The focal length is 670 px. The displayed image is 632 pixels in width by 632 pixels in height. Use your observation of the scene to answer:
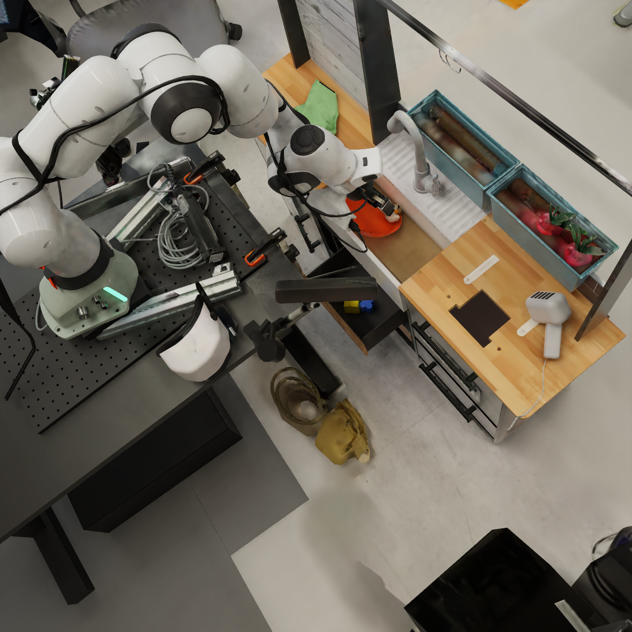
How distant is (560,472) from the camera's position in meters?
1.86

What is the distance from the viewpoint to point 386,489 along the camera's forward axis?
6.348 ft

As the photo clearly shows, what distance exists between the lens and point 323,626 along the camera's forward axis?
183.8cm

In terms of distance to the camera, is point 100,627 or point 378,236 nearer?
point 378,236

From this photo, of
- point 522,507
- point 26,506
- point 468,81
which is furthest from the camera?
point 468,81

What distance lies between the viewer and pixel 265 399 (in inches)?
82.80

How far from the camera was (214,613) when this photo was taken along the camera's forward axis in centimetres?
190.2

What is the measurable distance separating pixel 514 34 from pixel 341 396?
1.45 meters

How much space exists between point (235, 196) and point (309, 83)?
0.45 metres

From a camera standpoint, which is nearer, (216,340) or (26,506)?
(216,340)

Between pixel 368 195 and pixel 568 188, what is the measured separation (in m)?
0.97

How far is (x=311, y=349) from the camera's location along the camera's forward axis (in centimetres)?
205.9

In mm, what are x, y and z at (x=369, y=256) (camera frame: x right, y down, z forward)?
(126, -141, 1583)

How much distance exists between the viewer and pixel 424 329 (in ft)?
5.06

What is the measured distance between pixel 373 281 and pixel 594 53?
1.68 m

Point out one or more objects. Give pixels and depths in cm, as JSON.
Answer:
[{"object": "headset", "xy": [187, 351], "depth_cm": 129.6}, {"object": "white handheld gadget", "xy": [552, 312], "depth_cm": 135.1}, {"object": "radish", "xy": [573, 256], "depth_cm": 129.7}]

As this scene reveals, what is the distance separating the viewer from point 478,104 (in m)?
2.33

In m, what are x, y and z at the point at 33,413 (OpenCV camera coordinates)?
(-0.603, 0.207, 1.434)
